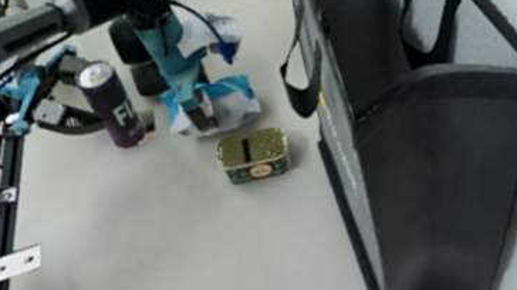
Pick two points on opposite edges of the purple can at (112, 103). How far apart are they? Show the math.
Physical size ≈ 5.5 cm
Edges: (95, 113), (129, 95)
Size in the image = √((129 - 95)² + (113 - 95)²) = 38 px
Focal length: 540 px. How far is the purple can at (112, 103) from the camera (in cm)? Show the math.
Depth = focal length · physical size / size in the image = 540 · 5.5 / 38 = 78.2 cm
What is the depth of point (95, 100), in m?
0.771
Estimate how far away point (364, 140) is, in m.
0.358
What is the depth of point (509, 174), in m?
0.425
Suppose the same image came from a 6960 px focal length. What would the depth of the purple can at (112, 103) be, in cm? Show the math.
Depth = focal length · physical size / size in the image = 6960 · 5.5 / 38 = 1007.4 cm
